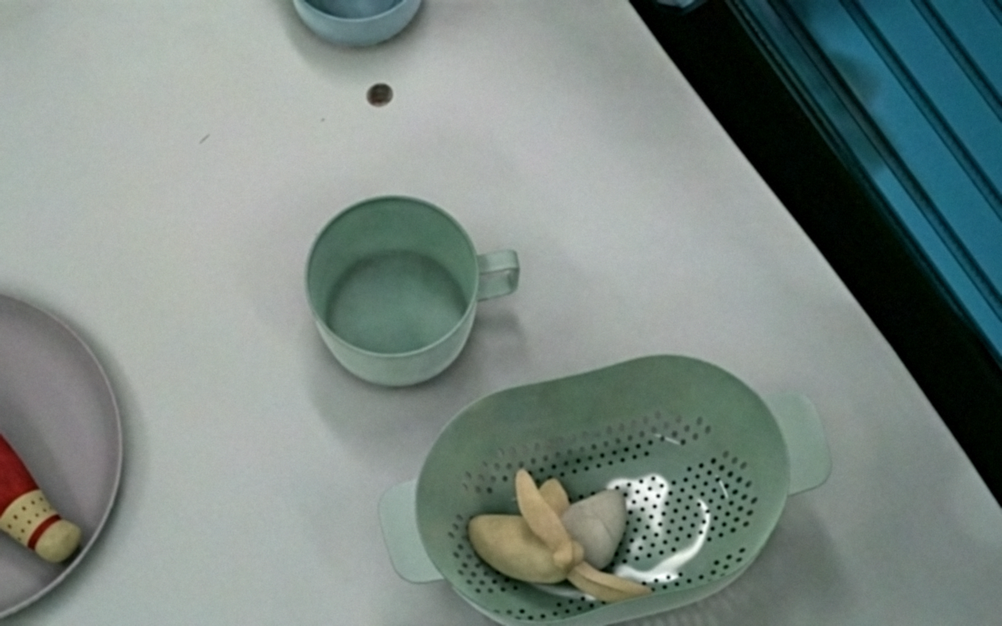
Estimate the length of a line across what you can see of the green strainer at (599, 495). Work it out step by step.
Actual span ≈ 31.3 cm
Edges: (386, 546), (827, 441)
Span in pixels = √((827 − 386)² + (546 − 441)²) = 453 px
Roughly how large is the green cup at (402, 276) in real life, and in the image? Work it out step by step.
Actual span ≈ 13.0 cm
Edges: (333, 354), (455, 219)
Span in pixels = √((455 − 333)² + (354 − 219)²) = 182 px
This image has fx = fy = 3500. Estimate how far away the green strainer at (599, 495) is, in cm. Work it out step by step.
Distance from the camera = focal length × actual span ÷ span in pixels = 3500 × 31.3 ÷ 453 = 241.8 cm
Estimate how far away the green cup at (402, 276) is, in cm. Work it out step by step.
Distance from the camera = focal length × actual span ÷ span in pixels = 3500 × 13.0 ÷ 182 = 250.0 cm
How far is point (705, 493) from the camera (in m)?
2.50
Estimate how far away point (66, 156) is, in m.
2.62
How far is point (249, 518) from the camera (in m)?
2.51
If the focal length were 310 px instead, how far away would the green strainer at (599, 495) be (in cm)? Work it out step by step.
Distance from the camera = focal length × actual span ÷ span in pixels = 310 × 31.3 ÷ 453 = 21.4 cm
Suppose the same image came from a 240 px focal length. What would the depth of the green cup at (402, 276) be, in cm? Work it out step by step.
Distance from the camera = focal length × actual span ÷ span in pixels = 240 × 13.0 ÷ 182 = 17.1 cm
